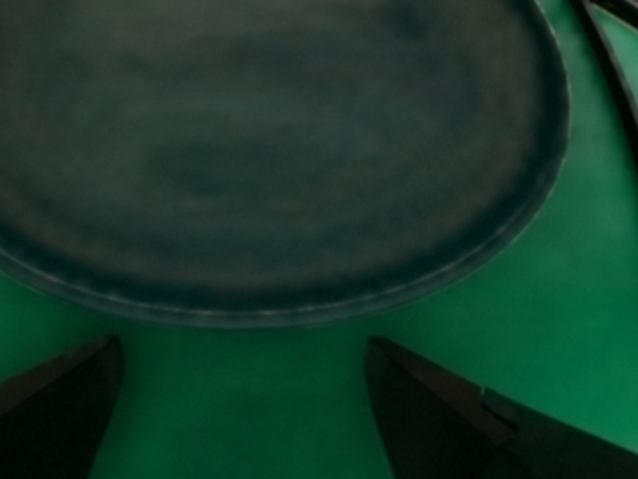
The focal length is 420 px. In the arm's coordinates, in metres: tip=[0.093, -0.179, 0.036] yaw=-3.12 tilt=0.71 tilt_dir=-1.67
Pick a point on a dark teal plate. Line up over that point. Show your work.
Dark teal plate: pixel (72, 67)
Where the gripper would land: (239, 347)
Error right in the image ≈ -0.053 m
Error up in the image ≈ 0.080 m
Image right, in the arm's axes = (cos(yaw), sin(yaw)) = (cos(-3.12), sin(-3.12)) = (-1.000, -0.022)
Image up, in the arm's axes = (-sin(yaw), cos(yaw)) = (0.022, -1.000)
Move = error right × image right + error up × image up = -0.053 × (-1.000, -0.022) + 0.080 × (0.022, -1.000) = (0.055, -0.079) m
New position = tip + move = (0.093, -0.179) + (0.055, -0.079) = (0.148, -0.258) m
Distance to move = √(0.055² + (-0.079)²) = 0.096 m
Already lined up (within 0.02 m)? 0.096 ≥ 0.02, so no
